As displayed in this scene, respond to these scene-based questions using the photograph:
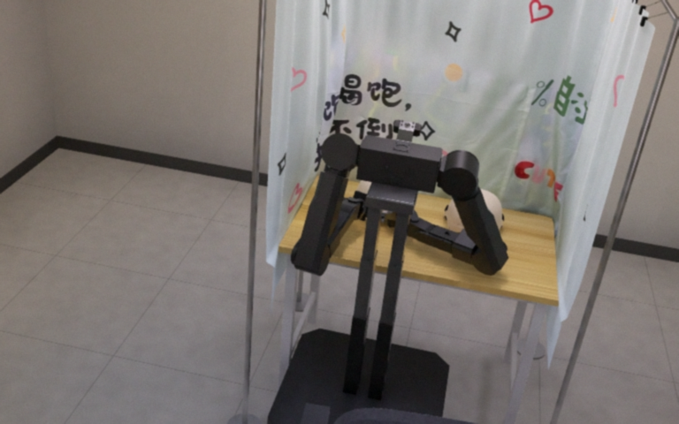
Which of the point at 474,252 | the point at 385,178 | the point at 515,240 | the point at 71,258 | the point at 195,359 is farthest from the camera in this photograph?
the point at 71,258

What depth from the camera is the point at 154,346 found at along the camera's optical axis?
3426mm

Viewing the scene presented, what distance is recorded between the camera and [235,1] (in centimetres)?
427.0

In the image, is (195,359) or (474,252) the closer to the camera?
(474,252)

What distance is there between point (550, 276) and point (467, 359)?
2.777 feet

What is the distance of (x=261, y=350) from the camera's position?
3.471 m

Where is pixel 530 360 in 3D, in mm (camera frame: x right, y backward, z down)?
(699, -2895, 547)

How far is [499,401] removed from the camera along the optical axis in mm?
3327

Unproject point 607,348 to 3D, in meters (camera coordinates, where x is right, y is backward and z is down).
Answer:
(1.262, -3.708, 0.642)

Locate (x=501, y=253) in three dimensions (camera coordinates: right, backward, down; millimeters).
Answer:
(563, -2736, 146)

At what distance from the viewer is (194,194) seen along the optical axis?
4.605 m

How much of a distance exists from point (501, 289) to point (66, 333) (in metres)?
1.912

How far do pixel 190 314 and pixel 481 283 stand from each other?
58.68 inches

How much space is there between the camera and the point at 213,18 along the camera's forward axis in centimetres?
434.2

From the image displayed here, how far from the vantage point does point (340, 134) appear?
2591 mm

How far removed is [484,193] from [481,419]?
0.942 meters

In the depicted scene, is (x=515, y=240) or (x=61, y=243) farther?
(x=61, y=243)

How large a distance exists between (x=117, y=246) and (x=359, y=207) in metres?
1.730

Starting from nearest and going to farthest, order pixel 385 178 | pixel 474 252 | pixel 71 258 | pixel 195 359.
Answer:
pixel 385 178
pixel 474 252
pixel 195 359
pixel 71 258

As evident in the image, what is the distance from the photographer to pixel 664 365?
3.638m

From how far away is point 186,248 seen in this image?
13.481 ft

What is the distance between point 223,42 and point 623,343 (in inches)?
103.33
